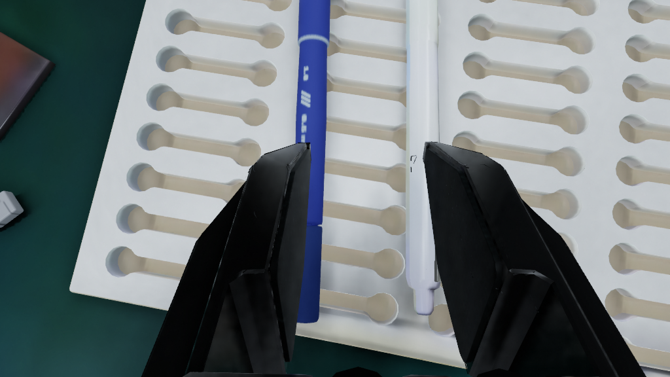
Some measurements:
**Could you estimate how far the spot at pixel x=243, y=259 is from the camera?**
5.7cm.

**How distant is the spot at pixel x=523, y=21 from the spot at pixel x=381, y=92?**
Approximately 5.9cm.

**Depth estimate for the spot at pixel x=122, y=336, please.**
Close to 15.1cm.

**how far away is the spot at pixel x=191, y=170 from the camera in this shot**
14.8cm or so.

**Please verify whether the lens is less than 30cm from the spot at pixel x=381, y=92. Answer yes or no.**
yes

